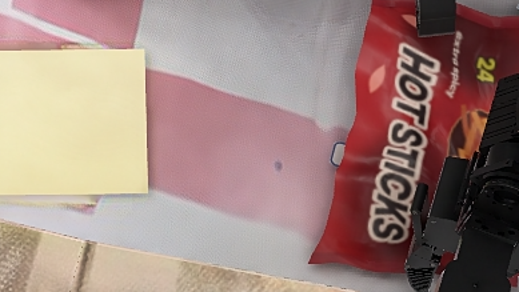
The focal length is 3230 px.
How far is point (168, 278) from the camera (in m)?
2.058
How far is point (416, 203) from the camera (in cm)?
235.6
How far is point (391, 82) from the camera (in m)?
2.469
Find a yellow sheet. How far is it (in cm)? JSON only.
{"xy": [102, 138], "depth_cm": 249.7}
